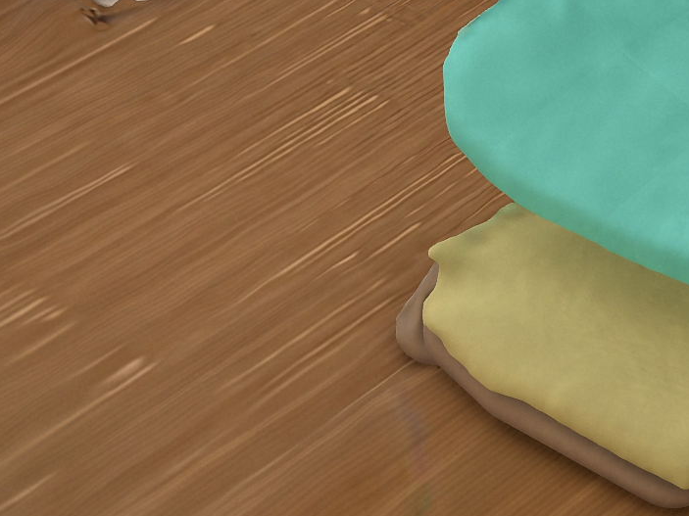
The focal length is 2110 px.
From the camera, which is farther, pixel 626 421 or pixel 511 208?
pixel 511 208

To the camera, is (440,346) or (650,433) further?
(440,346)

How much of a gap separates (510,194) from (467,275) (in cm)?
5.6

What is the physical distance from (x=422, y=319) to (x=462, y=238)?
5.4 cm

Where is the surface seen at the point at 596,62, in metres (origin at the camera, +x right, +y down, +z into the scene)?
(0.147, -0.114, 1.230)

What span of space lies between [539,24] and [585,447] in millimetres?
254

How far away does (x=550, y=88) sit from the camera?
48.26 inches

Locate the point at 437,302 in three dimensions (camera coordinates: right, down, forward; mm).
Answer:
(54, 26, 1229)

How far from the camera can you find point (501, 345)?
3.927 feet

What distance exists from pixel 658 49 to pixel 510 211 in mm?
131

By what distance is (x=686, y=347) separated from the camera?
1.19 m

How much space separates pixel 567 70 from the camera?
1.23 metres

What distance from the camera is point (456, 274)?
1236 mm

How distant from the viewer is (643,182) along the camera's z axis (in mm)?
1184

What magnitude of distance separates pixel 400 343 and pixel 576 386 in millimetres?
131

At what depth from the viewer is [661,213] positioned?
117.0 centimetres

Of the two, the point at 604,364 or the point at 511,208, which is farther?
the point at 511,208

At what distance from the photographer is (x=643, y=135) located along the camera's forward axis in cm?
120.0

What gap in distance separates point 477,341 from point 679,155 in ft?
0.51

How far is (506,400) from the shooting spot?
1198 millimetres

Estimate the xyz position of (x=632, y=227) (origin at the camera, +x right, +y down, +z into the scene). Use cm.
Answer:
(16.0, -1.7, 117.1)
